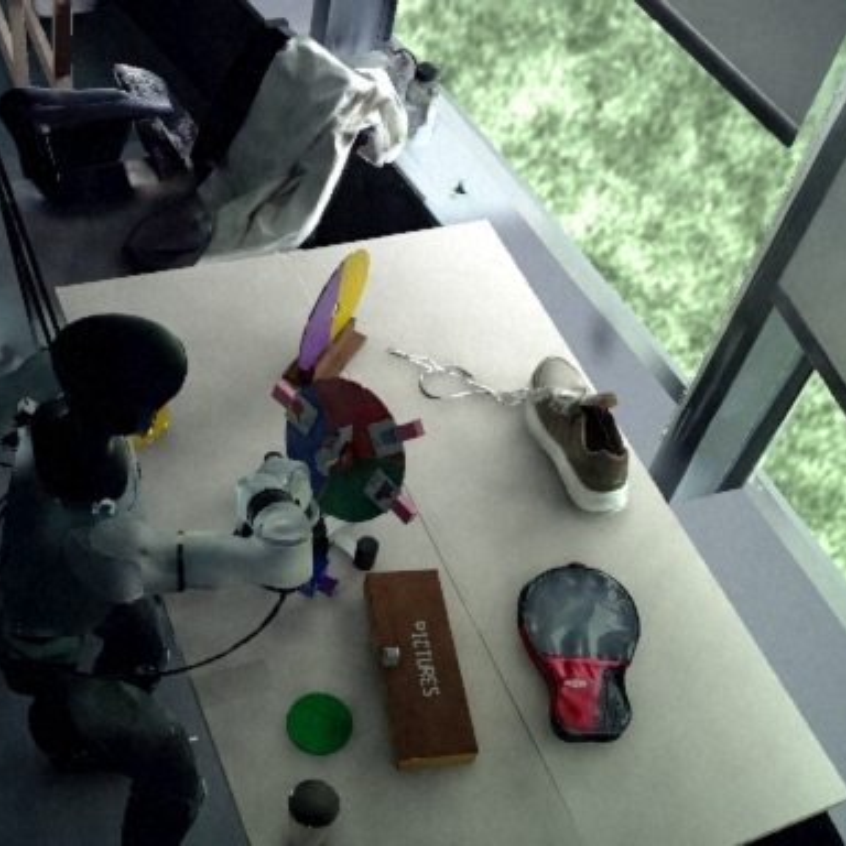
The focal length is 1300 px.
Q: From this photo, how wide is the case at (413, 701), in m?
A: Approximately 0.11 metres
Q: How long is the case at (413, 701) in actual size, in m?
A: Approximately 0.28 metres
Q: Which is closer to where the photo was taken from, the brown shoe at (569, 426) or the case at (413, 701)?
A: The case
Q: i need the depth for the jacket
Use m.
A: Approximately 2.48 metres
